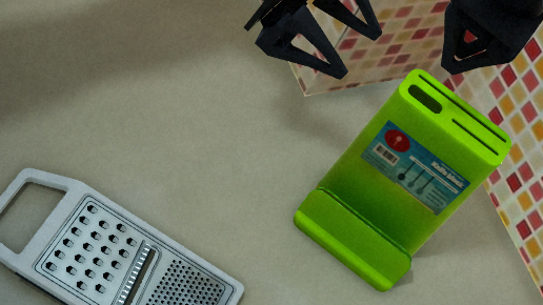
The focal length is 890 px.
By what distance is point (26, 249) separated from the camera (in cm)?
83.7

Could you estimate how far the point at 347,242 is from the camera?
0.961 metres

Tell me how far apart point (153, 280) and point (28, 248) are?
0.120 m

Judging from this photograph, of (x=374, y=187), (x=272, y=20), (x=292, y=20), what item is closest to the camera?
(x=292, y=20)

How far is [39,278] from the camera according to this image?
828 mm

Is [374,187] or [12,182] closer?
[12,182]

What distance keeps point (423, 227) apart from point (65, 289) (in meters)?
0.368

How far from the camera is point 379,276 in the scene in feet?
3.152

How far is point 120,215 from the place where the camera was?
2.916ft

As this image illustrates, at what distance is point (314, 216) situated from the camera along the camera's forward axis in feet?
3.166

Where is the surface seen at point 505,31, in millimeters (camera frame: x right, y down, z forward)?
(177, -92, 672)

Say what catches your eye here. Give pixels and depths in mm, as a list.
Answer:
- green knife block (410, 192): 911 mm

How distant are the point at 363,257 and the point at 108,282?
0.276 metres

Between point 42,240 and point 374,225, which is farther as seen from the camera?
point 374,225

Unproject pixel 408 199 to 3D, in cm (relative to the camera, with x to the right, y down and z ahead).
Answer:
(14.2, 4.8, 91.9)

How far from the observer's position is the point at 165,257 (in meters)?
0.886

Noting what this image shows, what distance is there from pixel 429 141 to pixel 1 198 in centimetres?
41.5

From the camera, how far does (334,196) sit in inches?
37.14
